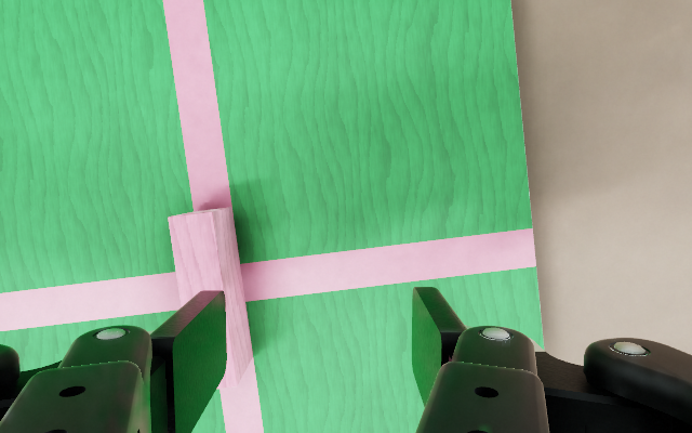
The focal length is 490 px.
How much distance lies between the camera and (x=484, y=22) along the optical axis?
171mm

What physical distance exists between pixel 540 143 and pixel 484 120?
0.035m

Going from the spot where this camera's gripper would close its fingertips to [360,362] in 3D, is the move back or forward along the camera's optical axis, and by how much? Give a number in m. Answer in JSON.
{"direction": "forward", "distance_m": 0.053}

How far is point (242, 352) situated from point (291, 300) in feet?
0.082

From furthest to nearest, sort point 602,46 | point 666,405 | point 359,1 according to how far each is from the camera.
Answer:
point 602,46 → point 359,1 → point 666,405

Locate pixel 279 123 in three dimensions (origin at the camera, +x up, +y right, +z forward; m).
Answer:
(0.033, -0.024, 0.174)

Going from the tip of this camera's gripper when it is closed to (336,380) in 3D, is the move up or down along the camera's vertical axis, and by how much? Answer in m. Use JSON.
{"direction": "down", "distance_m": 0.033}

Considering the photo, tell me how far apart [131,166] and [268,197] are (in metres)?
0.050

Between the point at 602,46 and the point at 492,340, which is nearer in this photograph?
the point at 492,340

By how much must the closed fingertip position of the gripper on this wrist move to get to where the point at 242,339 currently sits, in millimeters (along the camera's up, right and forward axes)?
(-15, -29, 41)

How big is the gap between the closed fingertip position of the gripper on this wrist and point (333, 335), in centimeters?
5.5

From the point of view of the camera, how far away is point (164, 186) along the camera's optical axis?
0.577 ft

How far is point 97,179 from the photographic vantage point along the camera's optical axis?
176 millimetres

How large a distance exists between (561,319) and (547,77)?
0.321 feet

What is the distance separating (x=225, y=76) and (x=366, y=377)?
0.395 feet

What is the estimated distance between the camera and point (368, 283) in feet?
0.585

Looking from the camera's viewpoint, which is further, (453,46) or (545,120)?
(545,120)

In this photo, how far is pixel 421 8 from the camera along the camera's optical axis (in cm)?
17.1

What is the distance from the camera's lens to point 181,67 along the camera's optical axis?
173 mm

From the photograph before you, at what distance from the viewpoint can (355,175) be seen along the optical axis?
0.576ft

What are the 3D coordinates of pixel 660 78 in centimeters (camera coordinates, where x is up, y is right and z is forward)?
(5.4, 12.4, 19.3)

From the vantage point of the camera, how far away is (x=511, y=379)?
54 mm

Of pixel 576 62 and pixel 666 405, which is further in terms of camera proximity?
pixel 576 62

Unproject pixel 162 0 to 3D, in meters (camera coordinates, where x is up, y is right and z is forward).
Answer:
(0.076, -0.064, 0.171)

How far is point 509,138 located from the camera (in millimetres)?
174

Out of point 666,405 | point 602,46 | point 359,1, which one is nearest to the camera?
point 666,405

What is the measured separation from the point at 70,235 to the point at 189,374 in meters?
0.110
